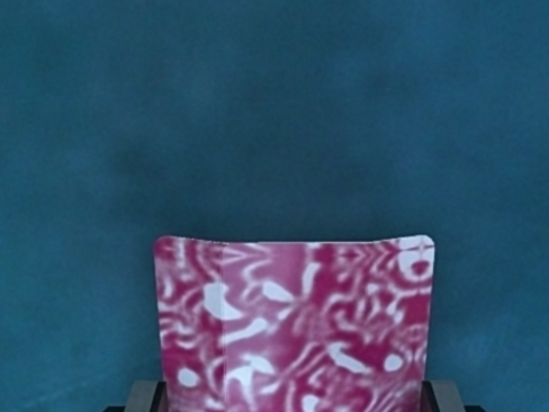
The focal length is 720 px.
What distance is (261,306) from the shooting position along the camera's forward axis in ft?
0.465

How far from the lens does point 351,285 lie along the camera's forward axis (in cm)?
14.0

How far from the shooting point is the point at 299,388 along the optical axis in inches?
5.85

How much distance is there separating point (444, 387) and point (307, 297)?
36 millimetres

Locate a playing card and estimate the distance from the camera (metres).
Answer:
(254, 379), 0.148 metres

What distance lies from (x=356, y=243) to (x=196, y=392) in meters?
0.047

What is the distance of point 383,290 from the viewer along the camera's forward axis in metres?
0.141

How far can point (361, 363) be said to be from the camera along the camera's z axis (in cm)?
14.6

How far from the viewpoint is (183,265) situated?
0.141m

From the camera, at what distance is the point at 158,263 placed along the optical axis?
14.3cm

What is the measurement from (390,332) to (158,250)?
0.162ft

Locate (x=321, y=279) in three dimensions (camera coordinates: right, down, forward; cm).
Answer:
(0.9, 1.4, 13.9)

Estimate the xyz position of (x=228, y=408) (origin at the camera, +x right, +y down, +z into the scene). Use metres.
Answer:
(-0.009, 0.042, 0.151)

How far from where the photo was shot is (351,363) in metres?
0.146
